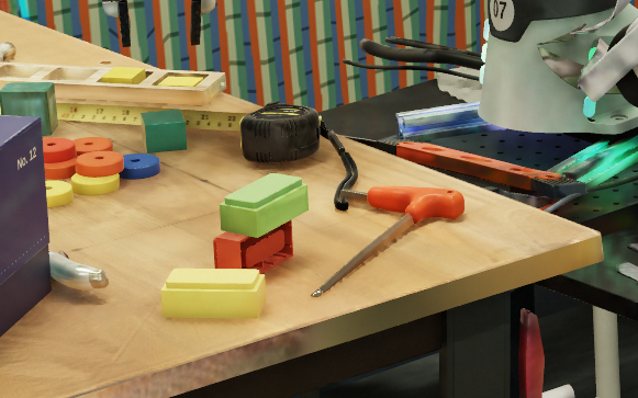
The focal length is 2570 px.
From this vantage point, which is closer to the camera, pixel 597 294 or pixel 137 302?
pixel 137 302

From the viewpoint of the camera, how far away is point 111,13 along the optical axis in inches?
79.74

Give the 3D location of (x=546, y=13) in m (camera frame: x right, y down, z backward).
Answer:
(0.204, -0.167, -2.302)

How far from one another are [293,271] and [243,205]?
62 mm

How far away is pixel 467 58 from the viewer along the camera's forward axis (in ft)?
8.60

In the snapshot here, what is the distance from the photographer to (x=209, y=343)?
1.65 meters

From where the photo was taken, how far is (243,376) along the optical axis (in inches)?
68.28

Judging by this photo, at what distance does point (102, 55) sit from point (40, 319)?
0.65 meters

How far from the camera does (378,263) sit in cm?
177.4

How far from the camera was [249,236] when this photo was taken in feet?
5.72

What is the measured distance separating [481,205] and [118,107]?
0.37m

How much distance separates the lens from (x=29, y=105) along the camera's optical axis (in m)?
2.08

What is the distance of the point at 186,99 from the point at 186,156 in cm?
14.0

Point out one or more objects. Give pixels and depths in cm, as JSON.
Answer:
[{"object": "orange handled screwdriver", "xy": [394, 201], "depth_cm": 186.5}, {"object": "tape measure", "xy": [266, 129], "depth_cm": 197.1}, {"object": "teal block", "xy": [171, 127], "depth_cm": 203.2}, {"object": "wooden tray", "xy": [85, 77], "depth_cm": 222.9}]

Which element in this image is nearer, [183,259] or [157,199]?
[183,259]

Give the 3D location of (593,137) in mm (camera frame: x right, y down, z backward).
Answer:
(252, -57, -2354)

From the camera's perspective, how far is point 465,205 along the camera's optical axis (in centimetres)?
188.1

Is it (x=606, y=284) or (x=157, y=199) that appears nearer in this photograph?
(x=157, y=199)
